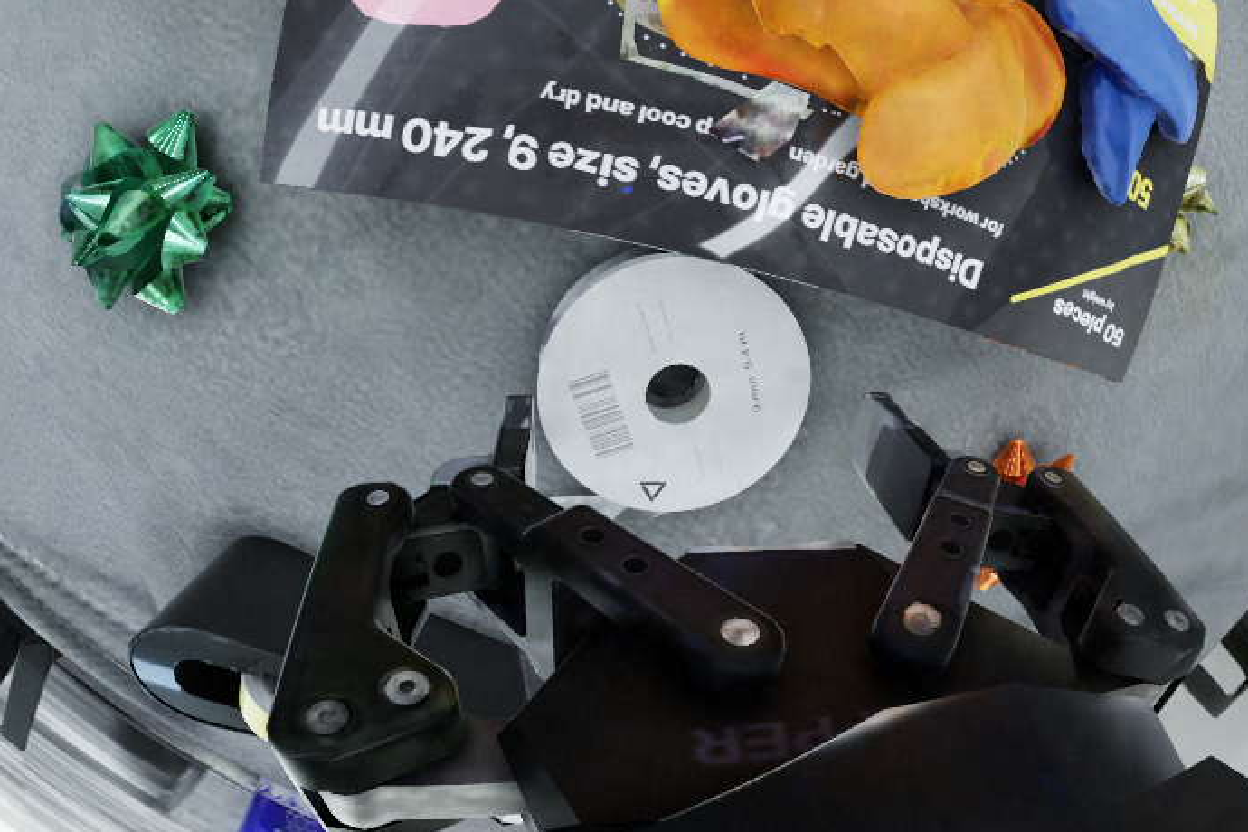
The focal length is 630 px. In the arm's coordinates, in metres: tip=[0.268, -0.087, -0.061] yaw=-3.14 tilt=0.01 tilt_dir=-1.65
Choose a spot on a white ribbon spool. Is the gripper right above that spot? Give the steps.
White ribbon spool: at (614, 322)
Going straight down, the gripper lands at: (678, 361)
Offset right in the image ~ -0.022 m
Offset up in the image ~ 0.019 m
Image right, in the arm's axes = (cos(yaw), sin(yaw)) = (cos(-3.14), sin(-3.14)) = (-1.000, -0.002)
Image up, in the arm's axes = (-sin(yaw), cos(yaw)) = (0.002, -1.000)
Move = offset right * image right + offset up * image up = -0.022 * (-1.000, -0.002) + 0.019 * (0.002, -1.000) = (0.022, -0.019) m
Target = tip + move = (0.268, -0.087) + (0.022, -0.019) = (0.290, -0.106) m
Distance to move = sqrt(0.022**2 + (-0.019)**2) = 0.029 m
Lined up (within 0.02 m)? 0.029 >= 0.02, so no
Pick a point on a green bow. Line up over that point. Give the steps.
Green bow: at (149, 203)
Going straight down, the gripper lands at: (678, 361)
Offset right in the image ~ -0.159 m
Offset up in the image ~ 0.062 m
Image right, in the arm's axes = (cos(yaw), sin(yaw)) = (cos(-3.14), sin(-3.14)) = (-1.000, -0.002)
Image up, in the arm's axes = (-sin(yaw), cos(yaw)) = (0.002, -1.000)
Move = offset right * image right + offset up * image up = -0.159 * (-1.000, -0.002) + 0.062 * (0.002, -1.000) = (0.159, -0.062) m
Target = tip + move = (0.268, -0.087) + (0.159, -0.062) = (0.427, -0.149) m
Distance to move = sqrt(0.159**2 + (-0.062)**2) = 0.171 m
Lined up already (within 0.02 m)? 0.171 >= 0.02, so no
